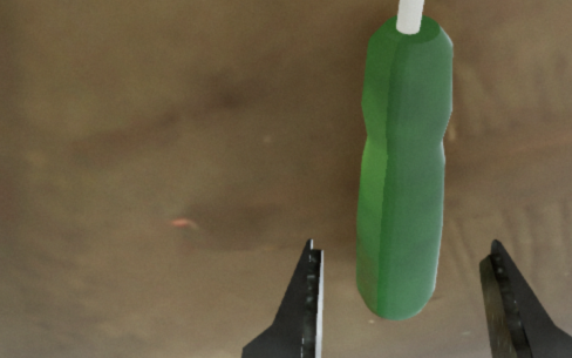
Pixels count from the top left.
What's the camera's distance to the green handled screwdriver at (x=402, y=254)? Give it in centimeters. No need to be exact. 16 cm
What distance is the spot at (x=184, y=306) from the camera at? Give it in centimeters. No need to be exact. 22 cm
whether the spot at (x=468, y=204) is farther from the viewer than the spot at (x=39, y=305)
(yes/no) no
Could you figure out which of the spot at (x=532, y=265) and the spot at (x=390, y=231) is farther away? the spot at (x=532, y=265)
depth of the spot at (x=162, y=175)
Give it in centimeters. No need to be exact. 17 cm
